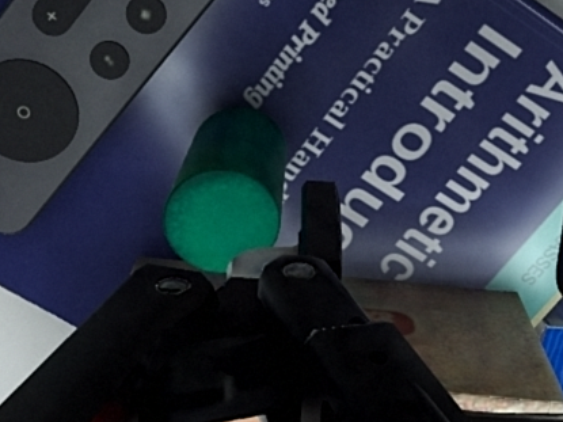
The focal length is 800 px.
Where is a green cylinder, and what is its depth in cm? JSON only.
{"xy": [238, 217], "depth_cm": 20.8}
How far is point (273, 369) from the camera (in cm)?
11.8
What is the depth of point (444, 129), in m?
0.258
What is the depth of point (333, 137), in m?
0.259
